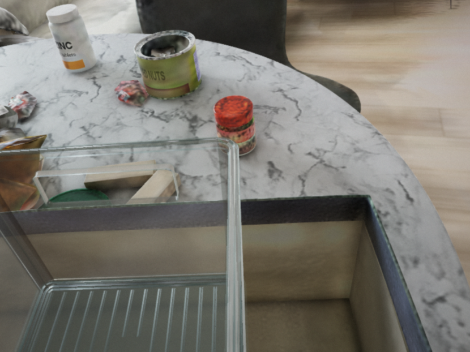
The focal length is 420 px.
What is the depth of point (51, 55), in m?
0.757
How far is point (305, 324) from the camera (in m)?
0.314
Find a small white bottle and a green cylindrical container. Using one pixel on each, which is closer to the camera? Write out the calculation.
Small white bottle: pixel (71, 26), depth ~ 64.0 cm
Green cylindrical container: pixel (158, 66), depth ~ 55.5 cm
Comparison: 55.5 < 64.0
Closer: green cylindrical container
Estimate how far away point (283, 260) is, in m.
0.296
